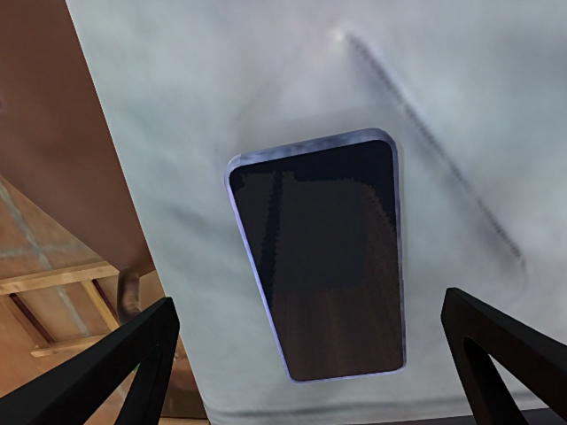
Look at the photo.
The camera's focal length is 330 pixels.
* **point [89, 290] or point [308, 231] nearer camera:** point [308, 231]
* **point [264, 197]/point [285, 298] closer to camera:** point [264, 197]
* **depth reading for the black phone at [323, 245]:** 16.1 cm
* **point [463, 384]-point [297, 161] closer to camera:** point [463, 384]
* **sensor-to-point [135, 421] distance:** 8.8 cm
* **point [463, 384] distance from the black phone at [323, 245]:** 8.1 cm
